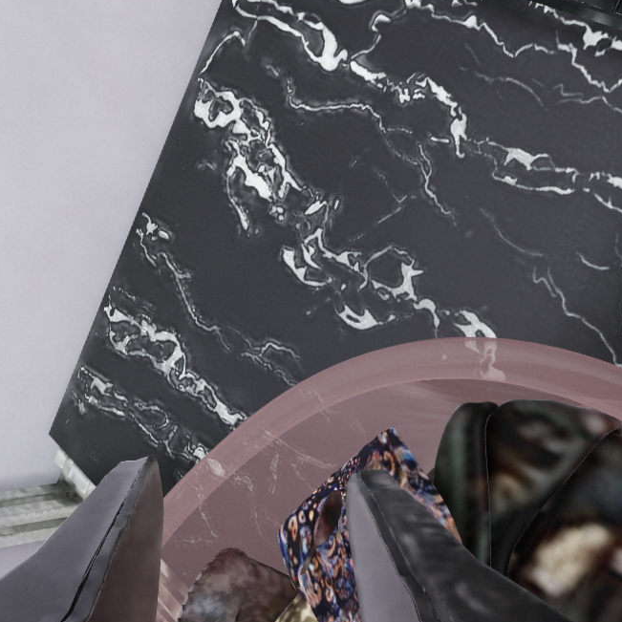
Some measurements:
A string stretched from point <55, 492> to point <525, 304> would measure 41cm.
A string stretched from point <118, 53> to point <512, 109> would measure 25cm.
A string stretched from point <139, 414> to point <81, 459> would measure 7cm.
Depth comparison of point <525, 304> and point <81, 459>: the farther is point <81, 459>.
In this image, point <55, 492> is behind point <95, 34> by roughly 16cm.
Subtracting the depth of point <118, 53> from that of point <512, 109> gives -12cm.
